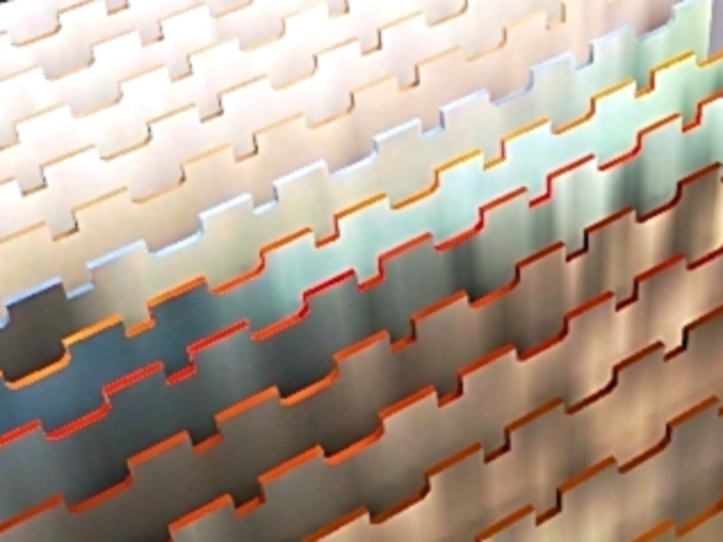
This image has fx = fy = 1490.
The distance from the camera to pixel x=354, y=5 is 14.0 inches.
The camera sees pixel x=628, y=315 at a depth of 11.3 inches.
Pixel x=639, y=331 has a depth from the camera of 11.6 inches.
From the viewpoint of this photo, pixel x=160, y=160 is 13.1 inches away.
